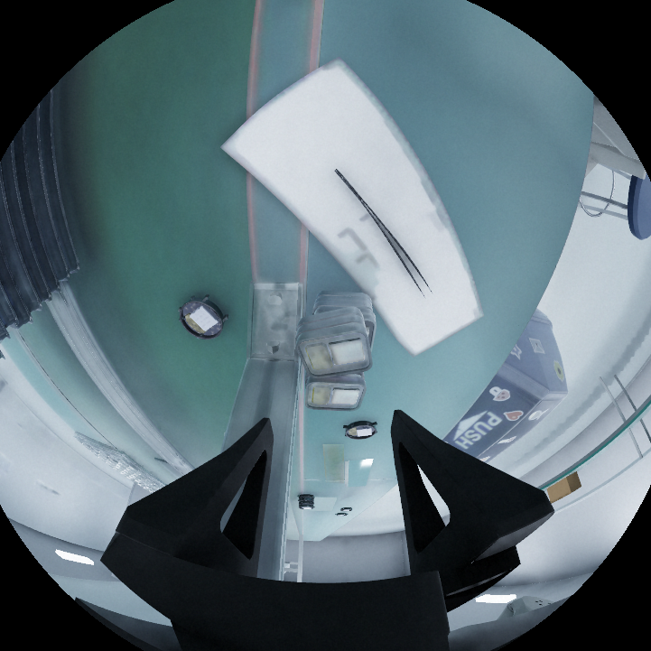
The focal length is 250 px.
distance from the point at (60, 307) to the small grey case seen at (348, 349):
13.6 in.
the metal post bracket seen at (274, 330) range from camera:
7.4 in.
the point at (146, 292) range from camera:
7.6 in.
